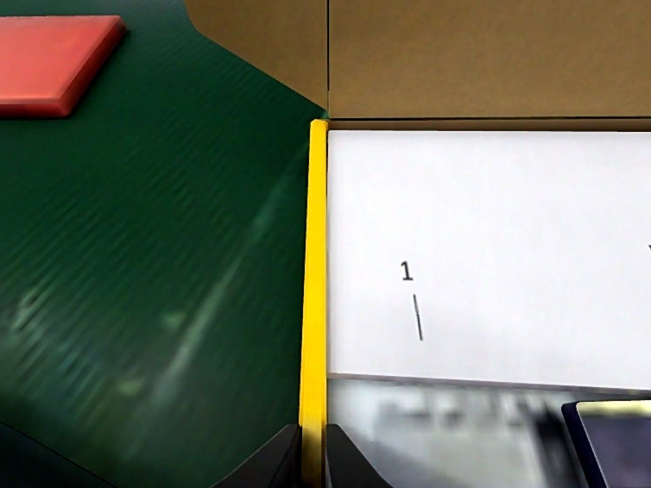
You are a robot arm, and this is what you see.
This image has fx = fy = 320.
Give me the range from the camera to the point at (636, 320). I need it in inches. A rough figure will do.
4 inches
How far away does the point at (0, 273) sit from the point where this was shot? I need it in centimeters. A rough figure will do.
15 centimeters
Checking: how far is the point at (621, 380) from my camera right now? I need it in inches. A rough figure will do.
3 inches
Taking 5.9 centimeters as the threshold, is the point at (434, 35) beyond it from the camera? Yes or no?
Yes
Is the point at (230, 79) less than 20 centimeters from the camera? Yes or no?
No
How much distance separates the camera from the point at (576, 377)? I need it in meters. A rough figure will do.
0.08 meters
